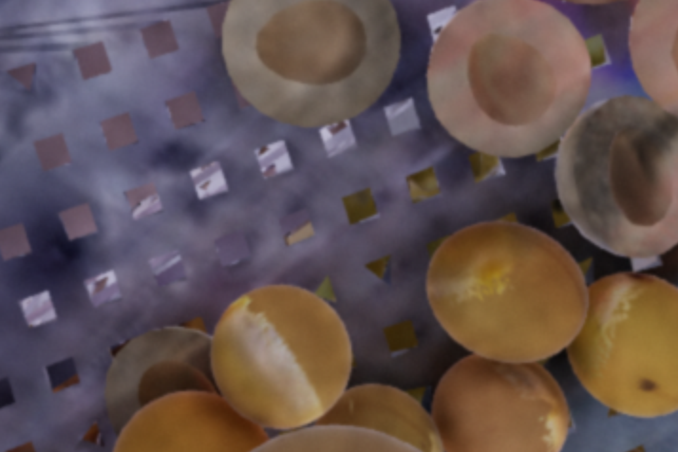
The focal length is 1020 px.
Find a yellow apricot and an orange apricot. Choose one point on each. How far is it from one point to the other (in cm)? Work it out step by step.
Yellow apricot: pixel (278, 342), depth: about 25.8 cm
Orange apricot: pixel (487, 411), depth: about 28.3 cm
Difference in the image plane: about 6.2 cm
Depth difference = 28.3 - 25.8 = 2.5 cm
Straight-line distance = sqrt(difference in the image plane^2 + depth difference^2) = sqrt(6.2^2 + 2.5^2) = 6.7 cm
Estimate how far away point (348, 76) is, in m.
0.279
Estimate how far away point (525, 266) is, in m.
0.275
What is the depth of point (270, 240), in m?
0.304
